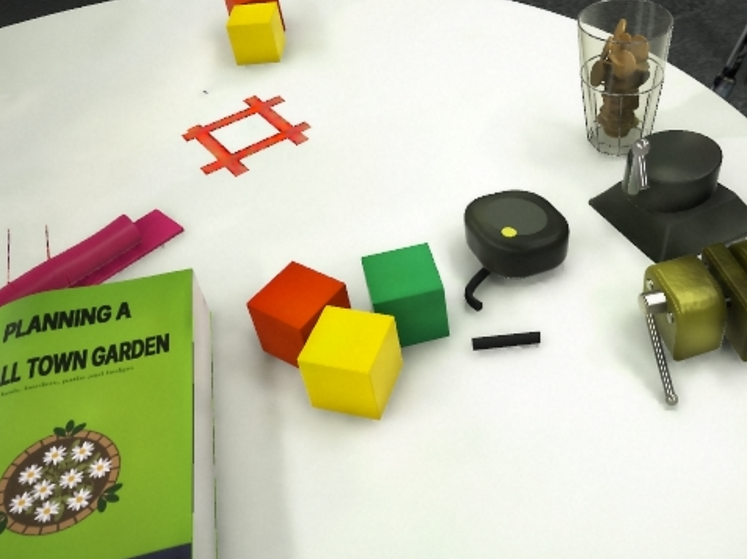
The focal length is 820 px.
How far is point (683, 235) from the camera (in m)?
0.616
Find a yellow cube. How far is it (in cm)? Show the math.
Position in the image: (368, 359)
Edge pixels: (340, 413), (359, 310)
Apparent span = sqrt((359 - 340)**2 + (413 - 310)**2) = 105 px
Actual span ~ 6.9 cm
Depth = focal length * actual span / apparent span = 820 * 6.9 / 105 = 53.9 cm
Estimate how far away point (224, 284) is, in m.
0.651
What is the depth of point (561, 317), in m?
0.589
